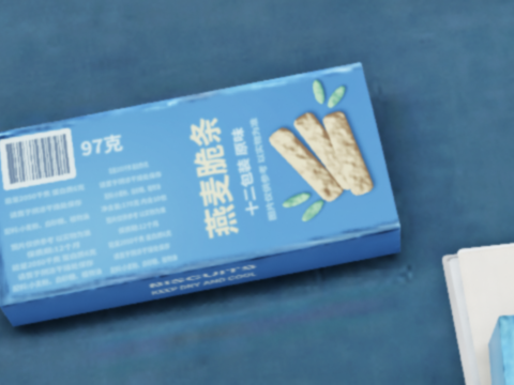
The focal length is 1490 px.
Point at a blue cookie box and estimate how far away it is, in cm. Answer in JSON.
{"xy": [152, 236], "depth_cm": 77.6}
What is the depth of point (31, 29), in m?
0.867
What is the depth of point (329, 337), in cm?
79.0
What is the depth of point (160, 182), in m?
0.787
